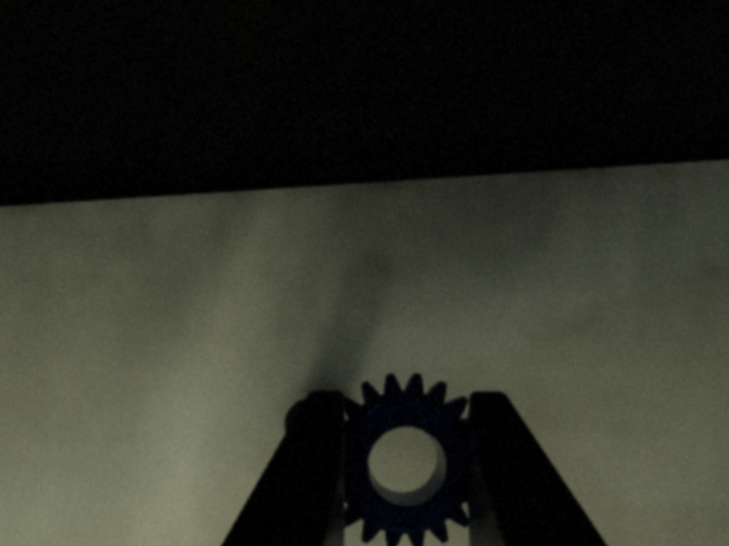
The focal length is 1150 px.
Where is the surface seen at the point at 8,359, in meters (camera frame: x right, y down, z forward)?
(-0.058, 0.014, 0.187)

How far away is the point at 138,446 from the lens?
7.31 inches

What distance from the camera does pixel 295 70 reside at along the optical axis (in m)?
0.198

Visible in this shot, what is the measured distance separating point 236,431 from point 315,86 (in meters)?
0.060

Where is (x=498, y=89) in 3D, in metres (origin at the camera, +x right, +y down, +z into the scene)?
(0.023, -0.031, 0.197)

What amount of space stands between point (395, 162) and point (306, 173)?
0.015m

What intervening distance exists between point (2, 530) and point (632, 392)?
0.104 metres

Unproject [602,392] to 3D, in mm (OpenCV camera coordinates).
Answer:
(39, 19, 186)

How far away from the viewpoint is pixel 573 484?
0.185 m

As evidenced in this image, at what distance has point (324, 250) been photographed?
7.42 inches

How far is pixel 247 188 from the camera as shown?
19.6cm

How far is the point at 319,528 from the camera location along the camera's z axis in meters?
0.114

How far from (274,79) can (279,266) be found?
0.110 feet

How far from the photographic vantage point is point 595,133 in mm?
196

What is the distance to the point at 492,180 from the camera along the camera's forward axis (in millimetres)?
189

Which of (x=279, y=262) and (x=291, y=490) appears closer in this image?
(x=291, y=490)

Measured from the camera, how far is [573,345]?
18.7cm

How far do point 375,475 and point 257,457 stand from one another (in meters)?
0.019

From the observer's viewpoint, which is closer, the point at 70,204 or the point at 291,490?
the point at 291,490
